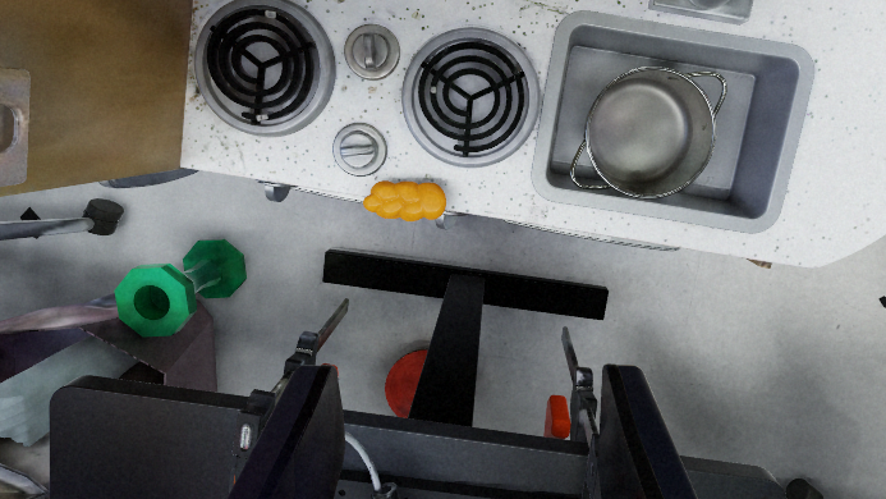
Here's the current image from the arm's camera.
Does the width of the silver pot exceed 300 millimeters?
No
